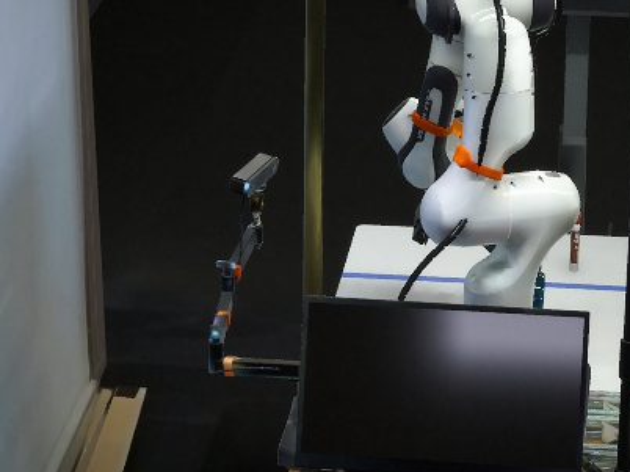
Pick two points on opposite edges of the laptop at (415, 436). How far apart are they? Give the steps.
True size ≈ 41.0 cm
Edge pixels: (296, 429), (582, 446)
Size in the image = √((582 − 296)² + (446 − 429)²) = 287 px
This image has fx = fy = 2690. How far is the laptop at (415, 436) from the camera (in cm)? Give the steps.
Distance from the camera = focal length × true size ÷ size in the image = 2690 × 41.0 ÷ 287 = 384.3 cm
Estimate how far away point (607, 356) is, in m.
4.607
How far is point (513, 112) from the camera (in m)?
4.108
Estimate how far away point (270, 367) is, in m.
4.203
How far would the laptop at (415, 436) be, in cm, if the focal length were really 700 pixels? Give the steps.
Distance from the camera = focal length × true size ÷ size in the image = 700 × 41.0 ÷ 287 = 100.0 cm
